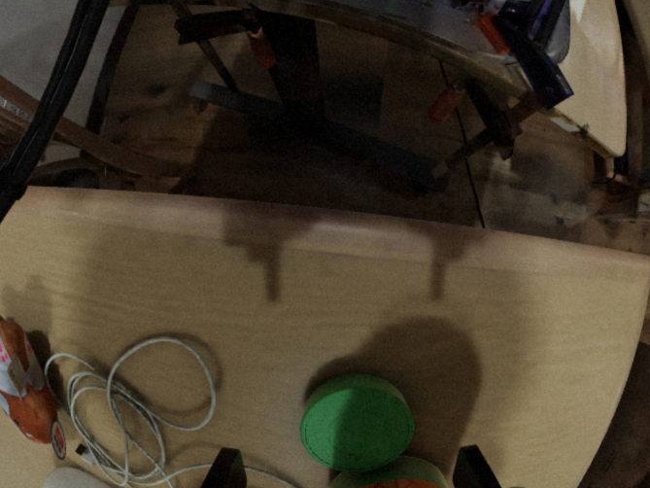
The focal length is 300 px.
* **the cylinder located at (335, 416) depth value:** 16 cm
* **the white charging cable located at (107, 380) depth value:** 18 cm
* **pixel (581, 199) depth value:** 89 cm
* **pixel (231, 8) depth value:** 92 cm
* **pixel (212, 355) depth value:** 18 cm
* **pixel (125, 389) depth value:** 18 cm
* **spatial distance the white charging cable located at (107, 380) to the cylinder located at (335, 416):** 17 cm
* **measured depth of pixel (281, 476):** 18 cm
